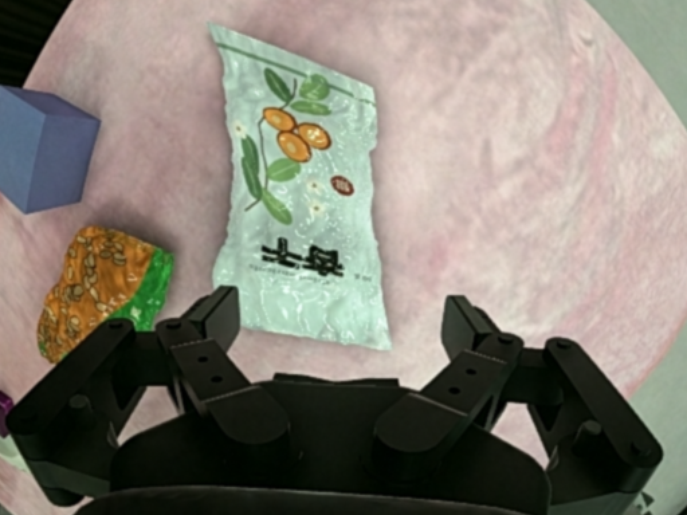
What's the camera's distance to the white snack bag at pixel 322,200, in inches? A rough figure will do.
9 in

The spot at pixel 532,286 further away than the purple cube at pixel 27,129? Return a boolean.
true

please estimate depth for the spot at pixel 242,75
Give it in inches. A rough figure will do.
8 in

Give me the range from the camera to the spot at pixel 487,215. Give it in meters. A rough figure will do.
0.26 m

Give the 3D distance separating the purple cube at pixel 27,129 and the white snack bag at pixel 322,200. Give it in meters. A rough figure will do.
0.22 m

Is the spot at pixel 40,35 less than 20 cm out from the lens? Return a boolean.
false

